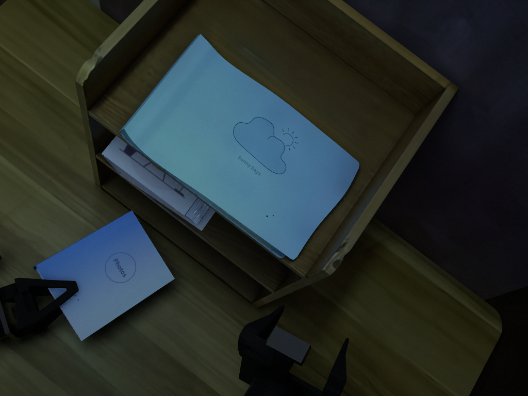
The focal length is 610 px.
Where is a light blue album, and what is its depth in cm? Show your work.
Location: (286, 173)
Edges: (158, 83), (325, 217)
Size in pixels = √((325 - 158)² + (217 - 83)²) = 214 px
Actual size ≈ 24.1 cm
Distance from the camera = focal length · actual size / size in pixels = 610 · 24.1 / 214 = 68.7 cm
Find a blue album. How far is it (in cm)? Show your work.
Location: (132, 270)
Edges: (82, 238), (128, 309)
Size in pixels = √((128 - 82)² + (309 - 238)²) = 85 px
Actual size ≈ 12.0 cm
Distance from the camera = focal length · actual size / size in pixels = 610 · 12.0 / 85 = 86.1 cm
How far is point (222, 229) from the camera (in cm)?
83.3
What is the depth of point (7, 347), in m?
0.899
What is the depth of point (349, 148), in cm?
72.8
